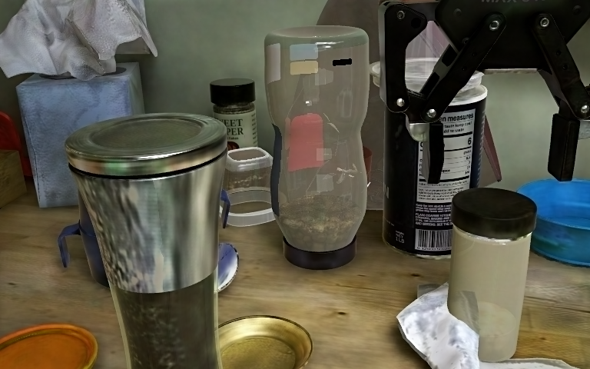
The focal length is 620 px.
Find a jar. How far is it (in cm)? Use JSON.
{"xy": [472, 299], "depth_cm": 38.9}
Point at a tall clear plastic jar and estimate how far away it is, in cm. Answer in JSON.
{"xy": [304, 194], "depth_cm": 49.2}
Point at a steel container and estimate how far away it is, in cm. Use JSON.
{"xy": [160, 158], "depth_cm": 22.2}
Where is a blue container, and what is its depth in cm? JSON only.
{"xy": [87, 242], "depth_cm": 49.6}
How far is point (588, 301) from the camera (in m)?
0.469
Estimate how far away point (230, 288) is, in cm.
50.3
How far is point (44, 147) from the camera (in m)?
0.648
